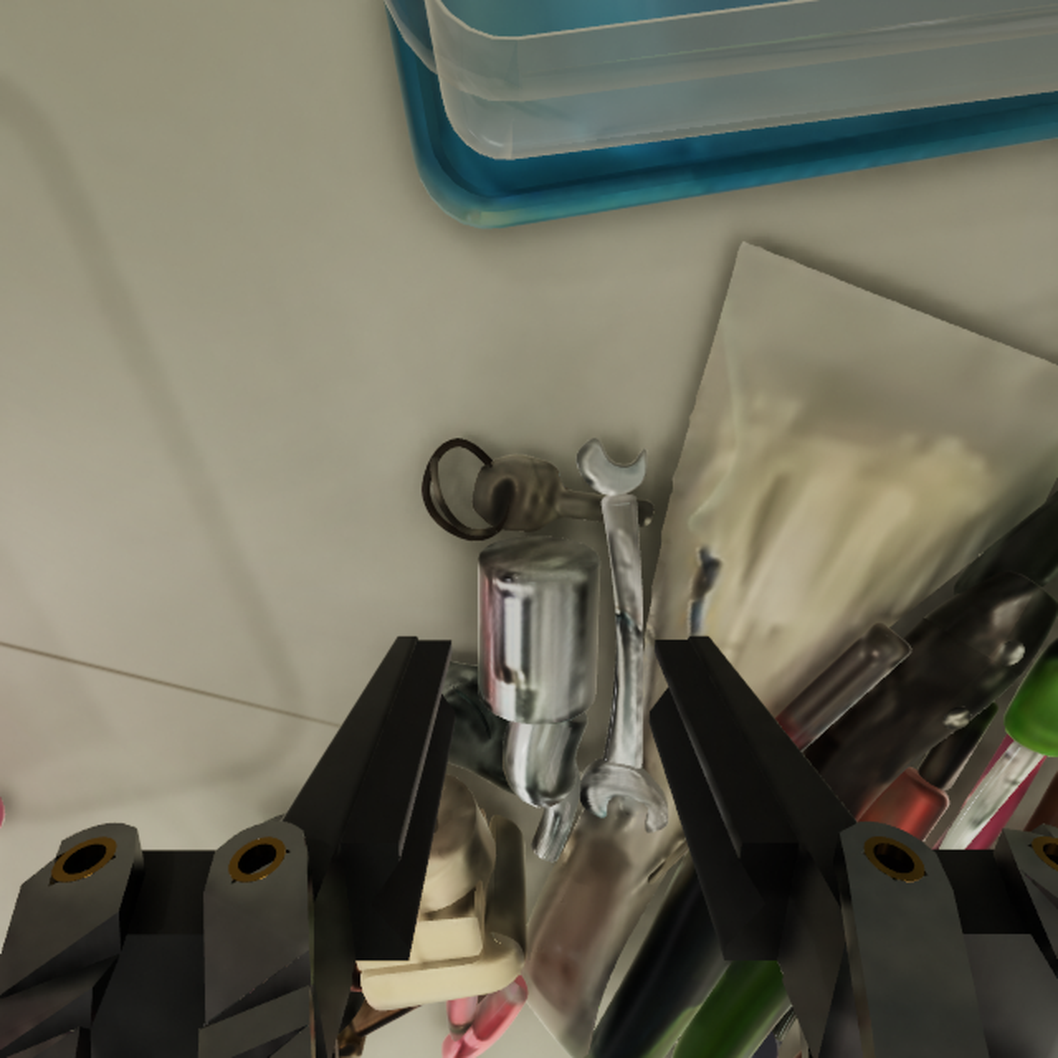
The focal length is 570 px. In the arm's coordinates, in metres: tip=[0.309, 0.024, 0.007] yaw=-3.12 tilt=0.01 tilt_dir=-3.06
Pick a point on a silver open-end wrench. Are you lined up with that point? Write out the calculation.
Silver open-end wrench: at (627, 698)
Going straight down, the gripper lands at: (551, 662)
Offset right in the picture ~ 0.024 m
Offset up in the picture ~ -0.027 m
Picture right, in the arm's axes = (cos(yaw), sin(yaw)) = (cos(-3.12), sin(-3.12)) = (-1.000, -0.022)
Picture up, in the arm's axes = (-sin(yaw), cos(yaw)) = (0.022, -1.000)
Move = offset right * picture right + offset up * picture up = 0.024 * (-1.000, -0.022) + (-0.027) * (0.022, -1.000) = (-0.025, 0.026) m
New position = tip + move = (0.309, 0.024) + (-0.025, 0.026) = (0.284, 0.050) m
Distance to move = sqrt((-0.025)**2 + 0.026**2) = 0.036 m
Lined up (within 0.02 m)? 0.036 >= 0.02, so no
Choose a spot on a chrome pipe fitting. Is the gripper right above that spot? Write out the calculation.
Chrome pipe fitting: at (552, 574)
Going straight down, the gripper lands at: (551, 662)
Offset right in the picture ~ 0.000 m
Offset up in the picture ~ 0.022 m
Picture right, in the arm's axes = (cos(yaw), sin(yaw)) = (cos(-3.12), sin(-3.12)) = (-1.000, -0.022)
Picture up, in the arm's axes = (-sin(yaw), cos(yaw)) = (0.022, -1.000)
Move = offset right * picture right + offset up * picture up = 0.000 * (-1.000, -0.022) + 0.022 * (0.022, -1.000) = (0.000, -0.022) m
New position = tip + move = (0.309, 0.024) + (0.000, -0.022) = (0.309, 0.002) m
Distance to move = sqrt(0.000**2 + (-0.022)**2) = 0.022 m
Lined up (within 0.02 m)? 0.022 >= 0.02, so no
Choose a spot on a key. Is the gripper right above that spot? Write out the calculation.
Key: at (506, 488)
Going straight down, the gripper lands at: (551, 662)
Offset right in the picture ~ -0.011 m
Offset up in the picture ~ 0.036 m
Picture right, in the arm's axes = (cos(yaw), sin(yaw)) = (cos(-3.12), sin(-3.12)) = (-1.000, -0.022)
Picture up, in the arm's axes = (-sin(yaw), cos(yaw)) = (0.022, -1.000)
Move = offset right * picture right + offset up * picture up = -0.011 * (-1.000, -0.022) + 0.036 * (0.022, -1.000) = (0.012, -0.036) m
New position = tip + move = (0.309, 0.024) + (0.012, -0.036) = (0.321, -0.012) m
Distance to move = sqrt(0.012**2 + (-0.036)**2) = 0.038 m
Lined up (within 0.02 m)? 0.038 >= 0.02, so no
